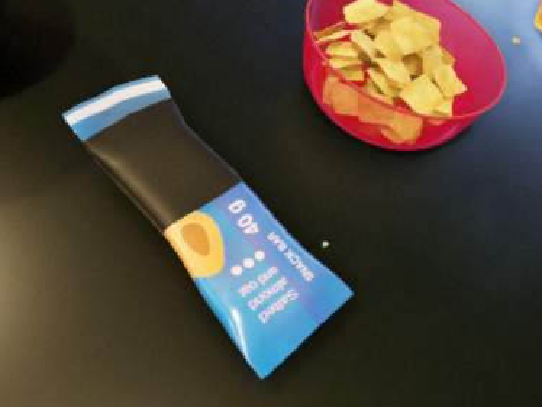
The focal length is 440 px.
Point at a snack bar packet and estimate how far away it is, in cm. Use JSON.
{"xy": [281, 275], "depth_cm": 18.0}
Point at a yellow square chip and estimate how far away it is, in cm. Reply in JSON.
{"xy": [432, 97], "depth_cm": 25.4}
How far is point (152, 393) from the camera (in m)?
0.156
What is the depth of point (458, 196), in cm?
24.8
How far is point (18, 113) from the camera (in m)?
0.207
